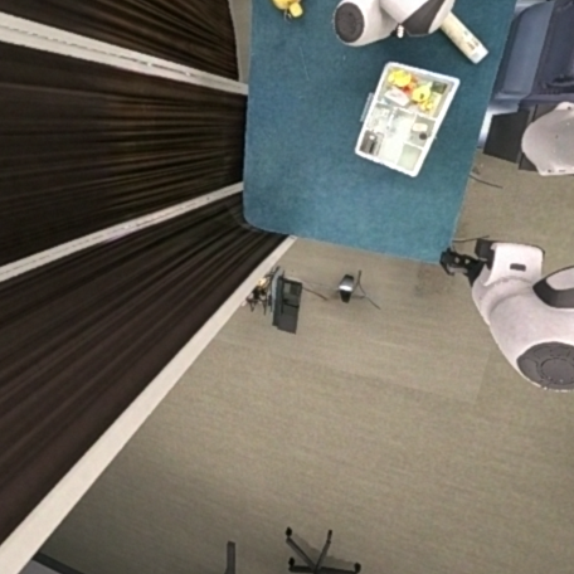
<question>Which is farther from the spot the photo was taken from, the long white cylinder located at [457, 37] or the dark electronic equipment located at [286, 317]? Format: JSON</question>
<answer>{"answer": "dark electronic equipment"}</answer>
<question>Pick the farther one: the spot at [59, 407] or the spot at [263, 234]. Format: JSON</question>
<answer>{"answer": "spot at [263, 234]"}</answer>
<question>distance from camera to the spot at [456, 16], in cm? Format: JSON</question>
<answer>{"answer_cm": 63.9}</answer>
<question>What depth does the camera see the spot at [539, 273] at, in cm? Format: JSON</question>
<answer>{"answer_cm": 45.8}</answer>
<question>Report the depth value at the white drawer organizer located at [393, 154]. (Unit: cm) Format: JSON</question>
<answer>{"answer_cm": 69.6}</answer>
